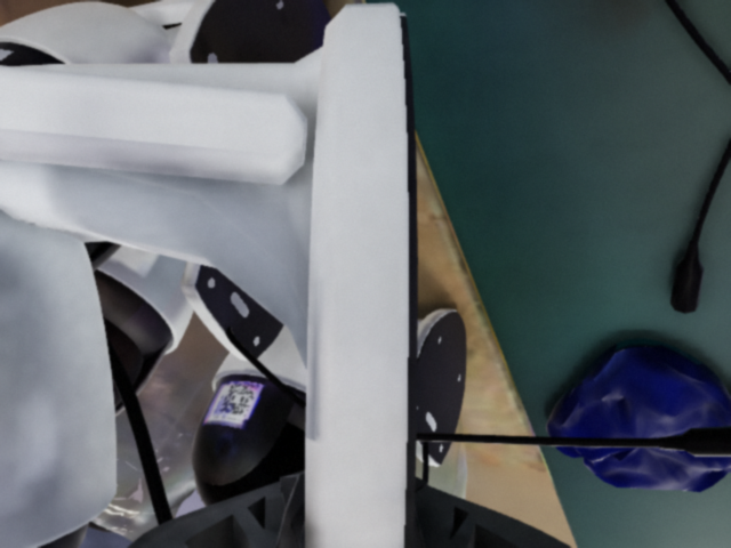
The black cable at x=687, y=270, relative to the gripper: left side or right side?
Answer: Right.
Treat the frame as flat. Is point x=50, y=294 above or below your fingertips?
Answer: Above.
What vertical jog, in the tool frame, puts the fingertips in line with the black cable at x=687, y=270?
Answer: Down 1.9 cm.
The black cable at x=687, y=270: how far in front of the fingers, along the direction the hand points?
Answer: 26.2 cm.
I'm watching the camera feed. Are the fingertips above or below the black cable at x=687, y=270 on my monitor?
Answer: Below.
